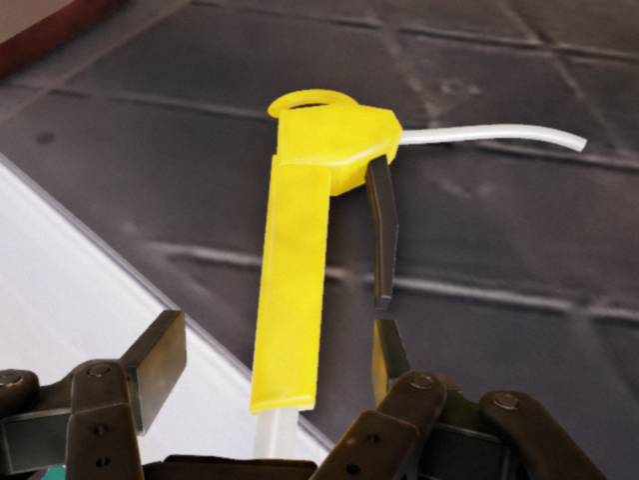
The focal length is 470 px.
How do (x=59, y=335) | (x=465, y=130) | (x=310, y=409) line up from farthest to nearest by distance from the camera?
(x=59, y=335) > (x=465, y=130) > (x=310, y=409)

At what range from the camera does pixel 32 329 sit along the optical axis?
0.276m

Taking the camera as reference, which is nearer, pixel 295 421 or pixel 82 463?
pixel 82 463

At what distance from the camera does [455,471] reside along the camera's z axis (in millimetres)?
108

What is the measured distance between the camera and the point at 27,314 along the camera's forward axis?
0.273 meters

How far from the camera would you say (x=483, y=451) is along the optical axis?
0.104 meters

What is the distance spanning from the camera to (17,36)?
0.261 meters

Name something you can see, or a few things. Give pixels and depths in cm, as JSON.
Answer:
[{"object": "yellow air blow gun", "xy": [288, 352], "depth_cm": 17.4}]

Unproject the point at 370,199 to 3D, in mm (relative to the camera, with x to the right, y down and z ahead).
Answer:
(24, -19, 223)

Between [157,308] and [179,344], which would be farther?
[157,308]

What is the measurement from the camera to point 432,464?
0.361ft

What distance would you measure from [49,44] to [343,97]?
180 mm

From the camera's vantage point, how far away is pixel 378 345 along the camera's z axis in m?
0.142

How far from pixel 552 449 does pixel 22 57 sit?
0.315 m

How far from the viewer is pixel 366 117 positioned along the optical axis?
225 millimetres

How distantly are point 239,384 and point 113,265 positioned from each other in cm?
9.1

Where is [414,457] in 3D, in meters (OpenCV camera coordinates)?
(0.018, 0.042, 0.091)

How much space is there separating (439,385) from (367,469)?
3.8cm
